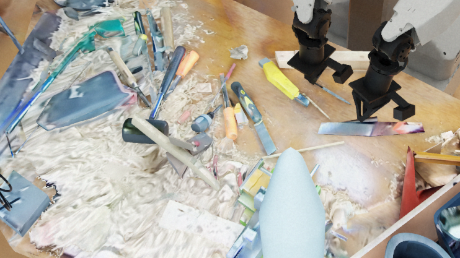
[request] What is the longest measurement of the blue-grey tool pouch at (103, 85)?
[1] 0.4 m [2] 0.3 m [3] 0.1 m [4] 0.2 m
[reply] 4
